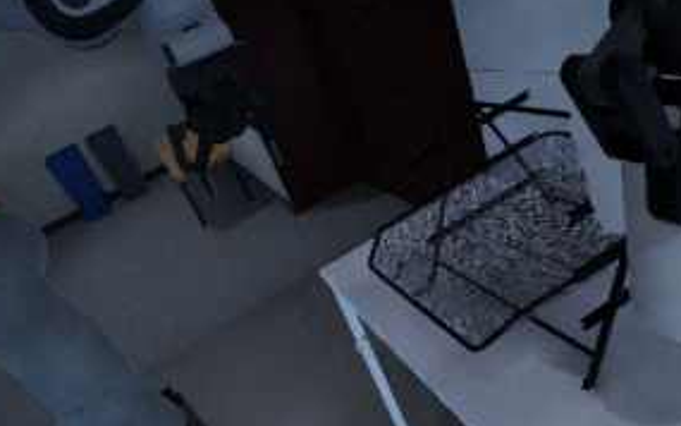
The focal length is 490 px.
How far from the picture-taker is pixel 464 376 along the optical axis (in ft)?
1.965

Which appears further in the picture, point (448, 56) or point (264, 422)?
point (448, 56)

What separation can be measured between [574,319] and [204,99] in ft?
1.726

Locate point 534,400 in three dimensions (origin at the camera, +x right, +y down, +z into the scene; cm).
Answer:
(21.4, 21.2, 53.9)

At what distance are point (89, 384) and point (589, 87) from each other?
615 mm

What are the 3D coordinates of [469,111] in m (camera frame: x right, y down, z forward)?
(0.450, -0.349, 1.805)

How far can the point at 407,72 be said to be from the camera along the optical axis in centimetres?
204.2

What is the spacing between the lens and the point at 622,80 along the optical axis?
0.183 meters

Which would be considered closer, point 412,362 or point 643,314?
point 643,314

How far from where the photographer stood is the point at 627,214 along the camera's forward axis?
0.935ft

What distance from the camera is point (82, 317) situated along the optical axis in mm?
579

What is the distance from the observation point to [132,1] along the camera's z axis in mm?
501

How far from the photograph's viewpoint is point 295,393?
5.659 feet

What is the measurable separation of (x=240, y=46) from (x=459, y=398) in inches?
18.54

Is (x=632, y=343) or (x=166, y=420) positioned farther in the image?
(x=166, y=420)

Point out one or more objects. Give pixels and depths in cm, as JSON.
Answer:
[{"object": "file tray rack", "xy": [608, 317], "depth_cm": 50.5}, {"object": "black mesh file tray", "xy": [402, 262], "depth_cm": 66.5}]

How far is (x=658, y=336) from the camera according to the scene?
0.561m

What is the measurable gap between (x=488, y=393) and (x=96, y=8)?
1.930ft
